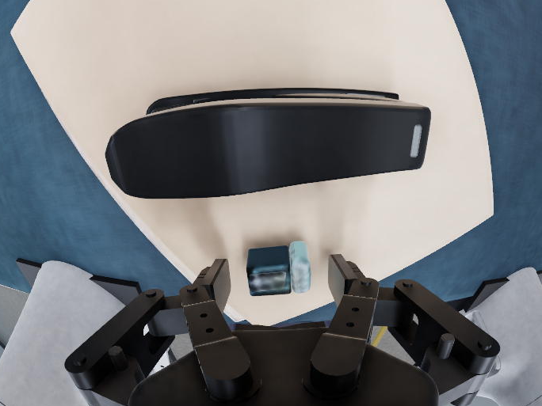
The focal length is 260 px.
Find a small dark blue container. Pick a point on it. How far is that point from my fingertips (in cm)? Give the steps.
Where the fingertips would meet: pixel (279, 273), depth ≈ 14.9 cm
Small dark blue container: pixel (265, 268), depth ≈ 13.7 cm
Ahead = object depth - fingertip depth = 13.7 - 14.9 = -1.2 cm
Right of the fingertips ≈ -0.7 cm
Down from the fingertips ≈ -0.5 cm
Distance = sqrt(ahead^2 + right^2 + down^2) = sqrt((-1.2)^2 + (-0.7)^2 + (-0.5)^2) = 1.5 cm
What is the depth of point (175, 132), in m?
0.066
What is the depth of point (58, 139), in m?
0.116
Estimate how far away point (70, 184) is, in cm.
13.3
